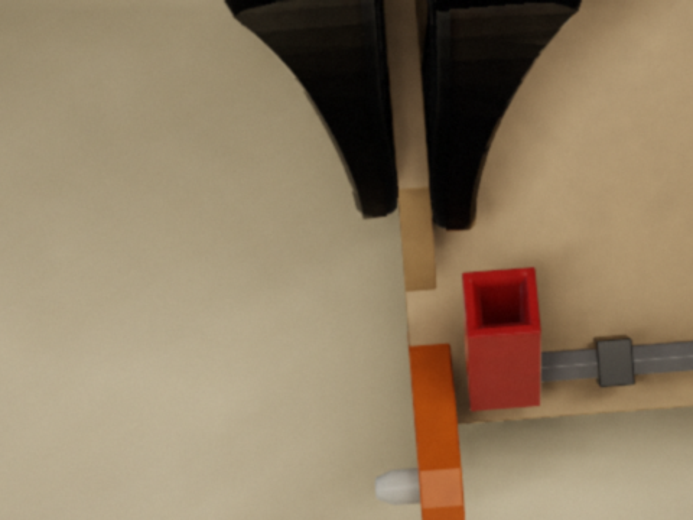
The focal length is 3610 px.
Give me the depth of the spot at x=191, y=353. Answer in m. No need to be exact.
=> 0.67 m
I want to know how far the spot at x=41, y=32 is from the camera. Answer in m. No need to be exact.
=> 0.69 m
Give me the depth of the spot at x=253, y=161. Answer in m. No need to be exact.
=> 0.68 m
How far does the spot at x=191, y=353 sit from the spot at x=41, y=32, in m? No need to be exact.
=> 0.07 m
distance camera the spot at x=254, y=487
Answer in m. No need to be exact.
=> 0.67 m
